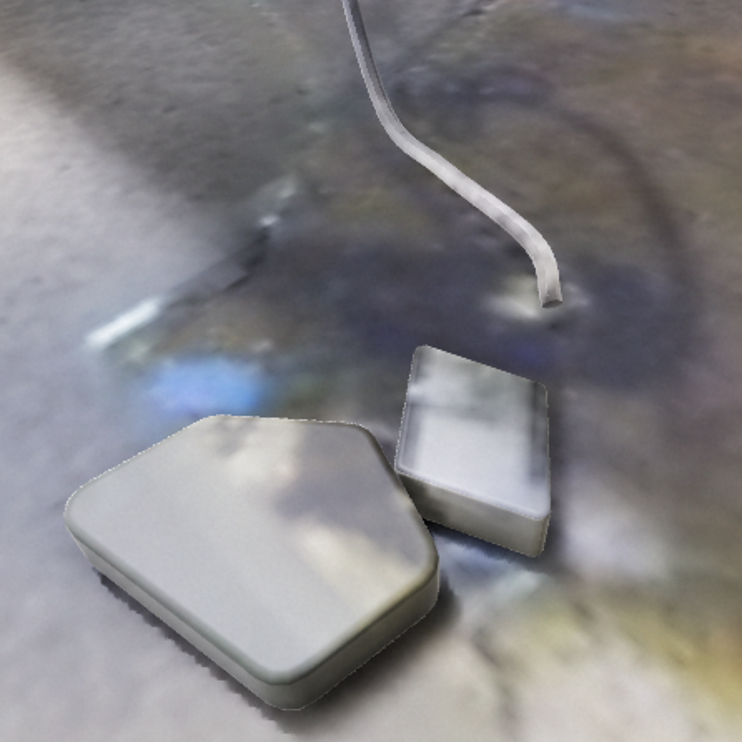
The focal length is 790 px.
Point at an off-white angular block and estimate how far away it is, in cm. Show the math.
Pixel: (262, 531)
Endpoints: (179, 431), (362, 665)
Size in the image = sqrt((362 - 179)^2 + (665 - 431)^2) = 297 px
Actual size ≈ 10.0 cm
Distance from the camera = focal length * actual size / size in the image = 790 * 10.0 / 297 = 26.6 cm
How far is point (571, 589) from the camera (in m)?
0.253
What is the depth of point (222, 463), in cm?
26.4
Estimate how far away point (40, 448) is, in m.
0.307
